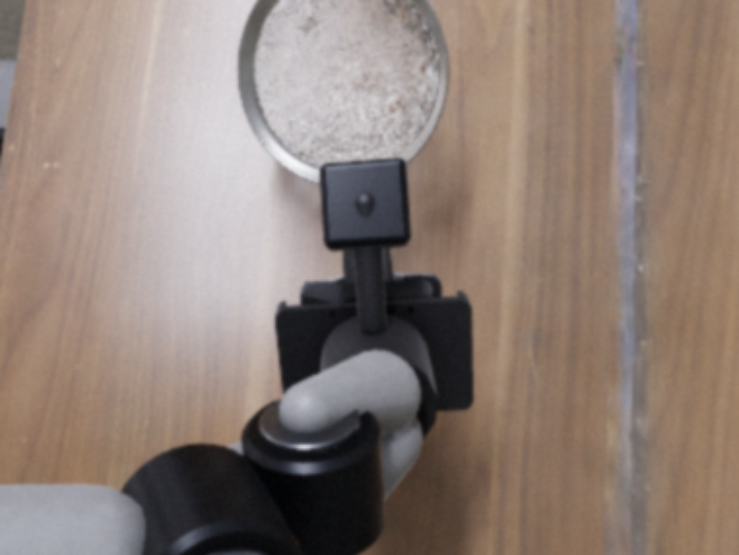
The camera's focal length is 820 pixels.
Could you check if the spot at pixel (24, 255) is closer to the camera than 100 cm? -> Yep
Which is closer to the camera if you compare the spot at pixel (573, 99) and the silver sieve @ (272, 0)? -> The silver sieve @ (272, 0)
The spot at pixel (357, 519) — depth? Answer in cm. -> 33.3 cm
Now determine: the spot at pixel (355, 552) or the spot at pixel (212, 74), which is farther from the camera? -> The spot at pixel (212, 74)
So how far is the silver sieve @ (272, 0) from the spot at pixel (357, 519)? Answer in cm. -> 32.9 cm
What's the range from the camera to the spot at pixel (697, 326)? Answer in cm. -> 60.2 cm
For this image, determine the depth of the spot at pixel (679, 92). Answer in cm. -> 62.9 cm
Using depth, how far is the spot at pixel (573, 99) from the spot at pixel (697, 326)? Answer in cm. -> 18.3 cm
